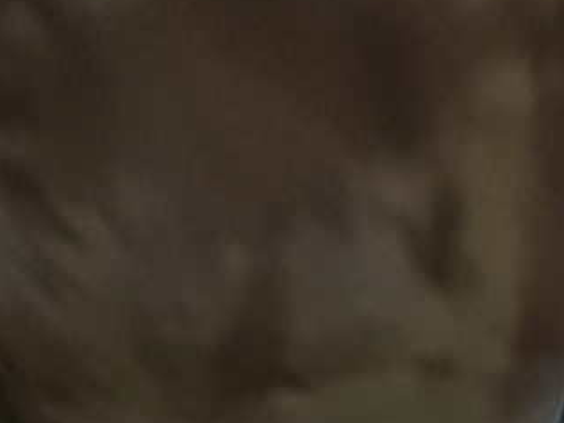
- Point (270,257) to point (302,340), how far? [mm] Format: JSON
- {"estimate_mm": 13}
- Work out how far point (125,384) is from the camera's viewpoint. [mm] Format: JSON
- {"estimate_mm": 77}
- Has point (273,409) got more than 100 millimeters of space between it and the camera? Format: JSON
- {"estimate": false}
- Tell me the distance between the camera and point (320,363). [mm] Format: JSON
- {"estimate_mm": 70}
- Looking at this photo, what's the depth of point (302,340)? [mm] Format: JSON
- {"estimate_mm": 69}
